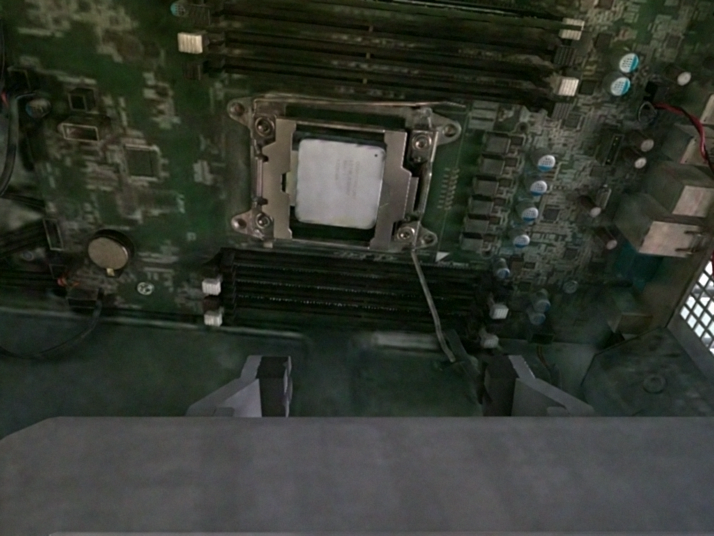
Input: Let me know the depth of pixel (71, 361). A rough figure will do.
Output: About 25 centimeters.
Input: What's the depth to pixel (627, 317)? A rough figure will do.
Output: About 26 centimeters from the camera.
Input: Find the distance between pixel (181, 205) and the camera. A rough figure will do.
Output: Roughly 25 centimeters.
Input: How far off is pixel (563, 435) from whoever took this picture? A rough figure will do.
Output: 13 centimeters.
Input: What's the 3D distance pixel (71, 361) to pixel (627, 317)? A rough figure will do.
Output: I'd say 28 centimeters.
